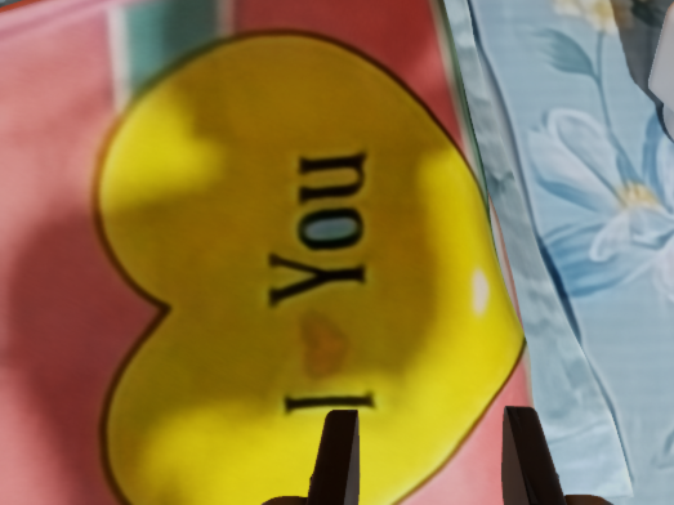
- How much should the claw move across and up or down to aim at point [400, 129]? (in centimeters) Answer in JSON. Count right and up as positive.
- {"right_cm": -1.1, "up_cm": 3.3}
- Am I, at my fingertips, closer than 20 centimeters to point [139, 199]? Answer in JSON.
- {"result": false}
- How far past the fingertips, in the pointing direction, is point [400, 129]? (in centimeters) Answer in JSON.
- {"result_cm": 25.2}
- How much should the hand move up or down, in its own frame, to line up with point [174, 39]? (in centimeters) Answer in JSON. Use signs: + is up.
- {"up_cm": 8.1}
